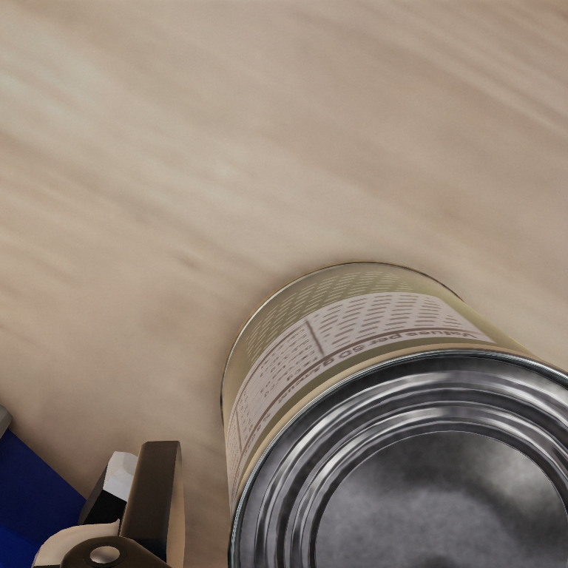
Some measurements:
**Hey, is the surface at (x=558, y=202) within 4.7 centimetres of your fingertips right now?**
no

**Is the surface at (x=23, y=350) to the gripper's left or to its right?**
Left.

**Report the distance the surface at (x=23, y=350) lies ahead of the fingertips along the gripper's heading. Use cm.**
The surface at (x=23, y=350): 4 centimetres.

